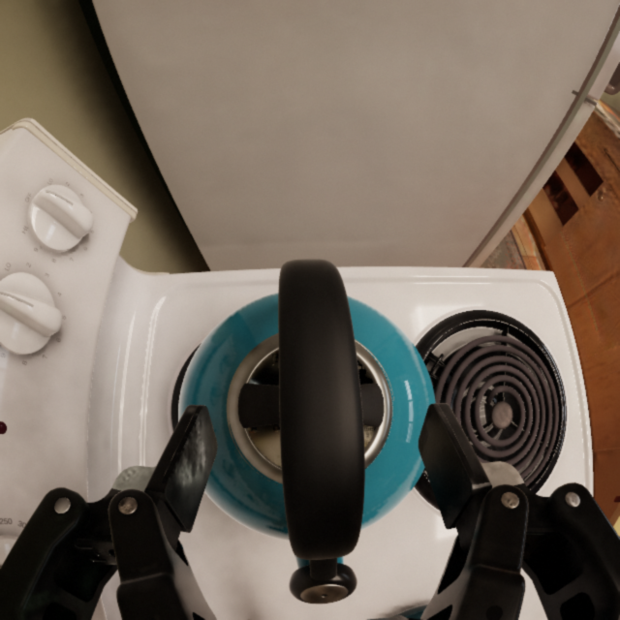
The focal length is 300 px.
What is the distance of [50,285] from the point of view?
14.9 cm

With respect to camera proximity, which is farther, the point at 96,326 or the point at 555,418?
the point at 555,418

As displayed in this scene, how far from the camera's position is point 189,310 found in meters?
0.324

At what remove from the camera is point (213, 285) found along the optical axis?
1.096 feet

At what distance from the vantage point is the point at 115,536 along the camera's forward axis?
1.61 inches

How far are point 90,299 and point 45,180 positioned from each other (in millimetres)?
97

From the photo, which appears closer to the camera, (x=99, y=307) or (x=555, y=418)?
(x=99, y=307)

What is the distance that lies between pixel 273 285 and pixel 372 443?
220 mm

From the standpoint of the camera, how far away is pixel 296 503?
8.5cm

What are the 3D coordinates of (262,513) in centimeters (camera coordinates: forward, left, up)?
(15.2, 2.9, -12.3)

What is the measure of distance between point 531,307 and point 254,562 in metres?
0.446

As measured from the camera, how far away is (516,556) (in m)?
0.035

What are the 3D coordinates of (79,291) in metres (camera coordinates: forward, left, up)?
(0.172, 0.165, 0.014)

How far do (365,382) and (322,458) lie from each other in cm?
9.5

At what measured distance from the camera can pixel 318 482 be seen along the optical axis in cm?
8.5

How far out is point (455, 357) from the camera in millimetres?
294

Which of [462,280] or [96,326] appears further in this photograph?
[462,280]
